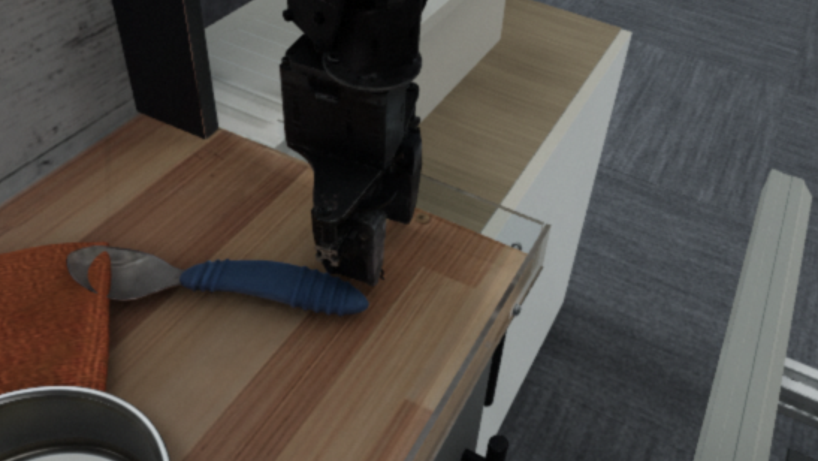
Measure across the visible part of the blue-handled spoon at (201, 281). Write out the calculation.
True size ≈ 12.9 cm
Edge pixels: (67, 269), (364, 296)
Size in pixels = √((364 − 67)² + (296 − 269)²) = 298 px
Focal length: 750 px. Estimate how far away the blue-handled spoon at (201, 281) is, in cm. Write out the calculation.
Distance from the camera = focal length × true size ÷ size in pixels = 750 × 12.9 ÷ 298 = 32.5 cm
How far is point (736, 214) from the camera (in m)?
1.344
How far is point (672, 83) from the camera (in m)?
1.665
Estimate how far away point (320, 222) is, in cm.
28.7
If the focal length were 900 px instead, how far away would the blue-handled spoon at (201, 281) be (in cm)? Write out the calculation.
Distance from the camera = focal length × true size ÷ size in pixels = 900 × 12.9 ÷ 298 = 39.0 cm
